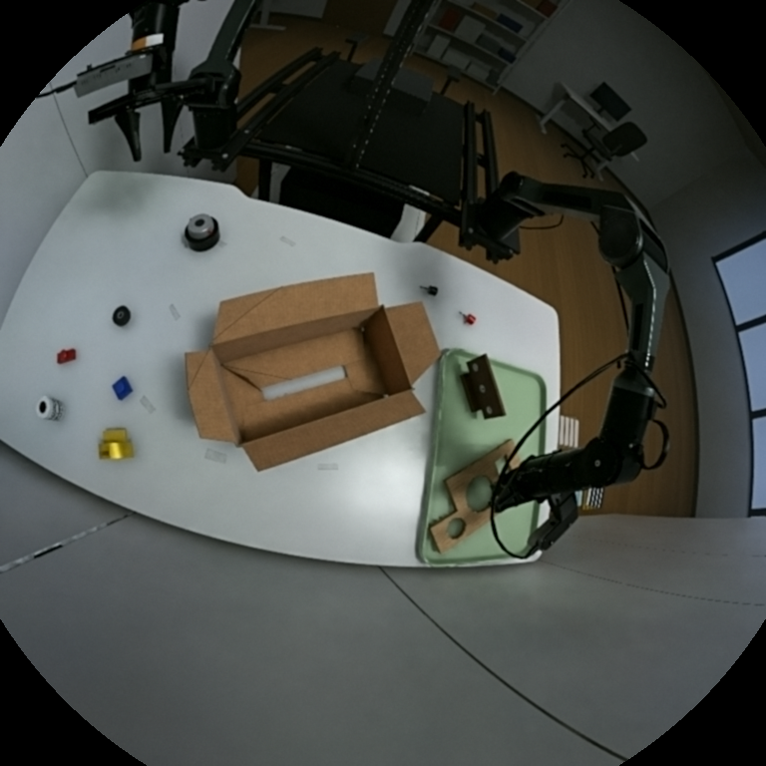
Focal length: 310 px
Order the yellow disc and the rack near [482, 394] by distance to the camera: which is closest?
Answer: The yellow disc.
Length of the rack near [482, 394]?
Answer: 10.6 centimetres.
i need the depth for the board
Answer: 48.2 centimetres.
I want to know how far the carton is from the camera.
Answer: 42.4 centimetres.
